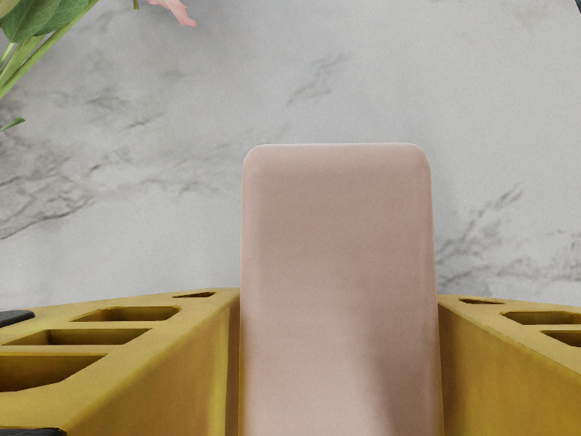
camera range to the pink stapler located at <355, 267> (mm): 65
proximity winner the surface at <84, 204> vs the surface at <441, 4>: surface at <84, 204>
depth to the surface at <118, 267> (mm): 207
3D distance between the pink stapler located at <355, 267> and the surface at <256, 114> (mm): 183
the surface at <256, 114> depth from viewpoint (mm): 239
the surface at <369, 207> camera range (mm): 66
